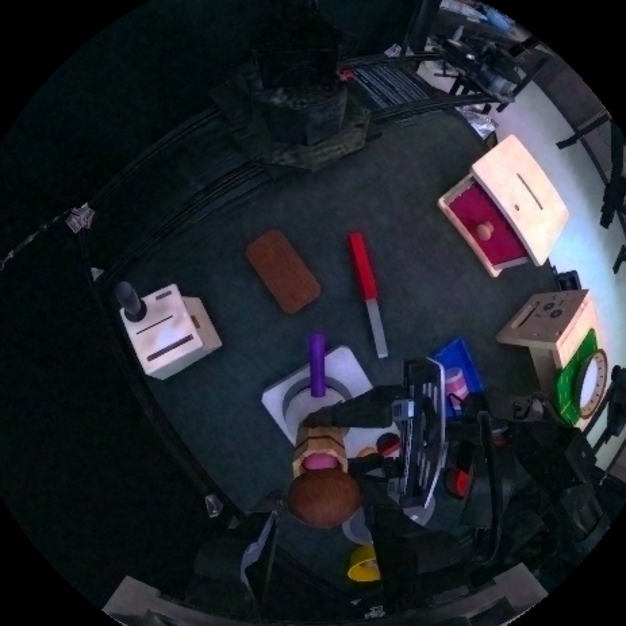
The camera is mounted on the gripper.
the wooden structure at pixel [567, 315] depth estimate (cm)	20.5
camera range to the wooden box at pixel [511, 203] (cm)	21.2
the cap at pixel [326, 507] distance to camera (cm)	10.5
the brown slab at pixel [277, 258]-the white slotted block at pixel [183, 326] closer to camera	white slotted block
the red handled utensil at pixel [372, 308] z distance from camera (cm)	31.2
